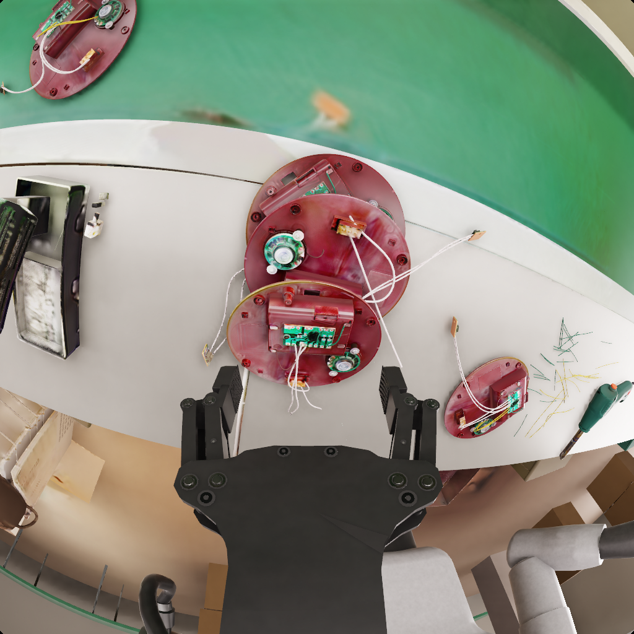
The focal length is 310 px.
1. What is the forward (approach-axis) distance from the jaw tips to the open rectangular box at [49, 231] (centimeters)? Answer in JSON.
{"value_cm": 9.0}
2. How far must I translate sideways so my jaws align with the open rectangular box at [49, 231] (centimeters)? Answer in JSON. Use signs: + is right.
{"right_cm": -23.9}
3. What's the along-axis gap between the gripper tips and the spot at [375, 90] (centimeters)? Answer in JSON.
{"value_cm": 13.5}
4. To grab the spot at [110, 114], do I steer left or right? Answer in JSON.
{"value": "left"}
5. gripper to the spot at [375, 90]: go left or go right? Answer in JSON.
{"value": "right"}
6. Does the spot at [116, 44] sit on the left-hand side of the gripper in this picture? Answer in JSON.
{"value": true}
